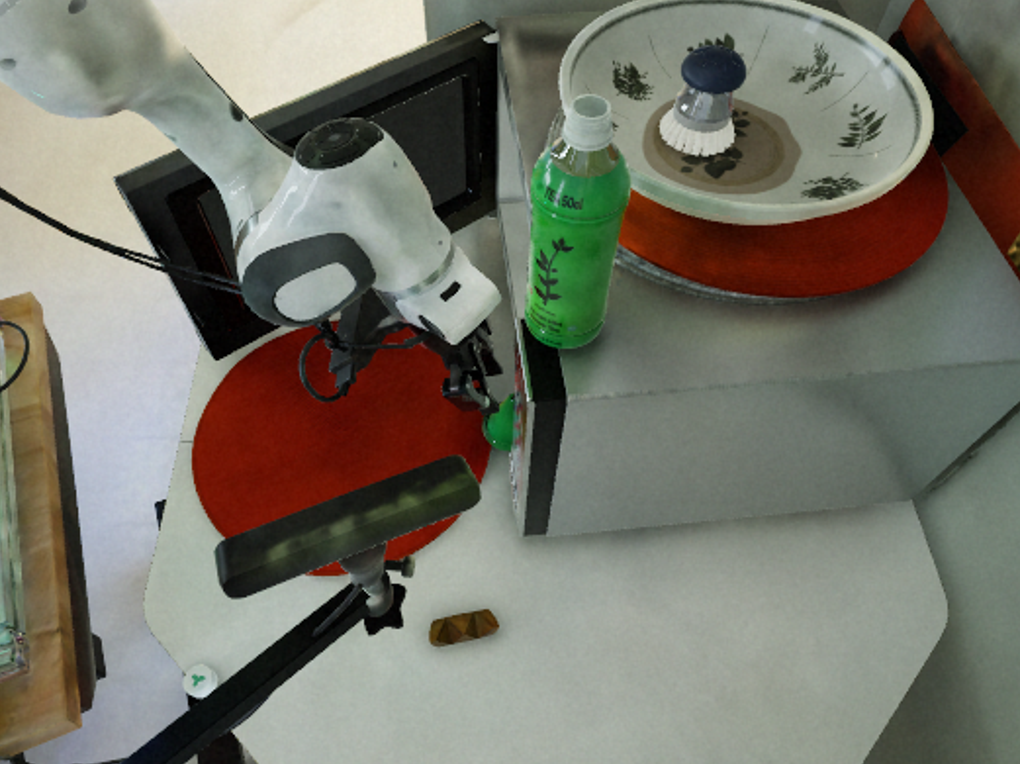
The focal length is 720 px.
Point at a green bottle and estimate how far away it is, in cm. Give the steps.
Pixel: (560, 185)
Opposite edges: (530, 219), (622, 223)
Size in pixels = √((622 − 530)² + (223 − 219)²) = 92 px
Physical size ≈ 6.3 cm
Distance from the camera = focal length × physical size ÷ size in pixels = 720 × 6.3 ÷ 92 = 49.3 cm
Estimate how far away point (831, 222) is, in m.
0.663
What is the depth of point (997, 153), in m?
0.714
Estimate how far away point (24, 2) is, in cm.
40.2
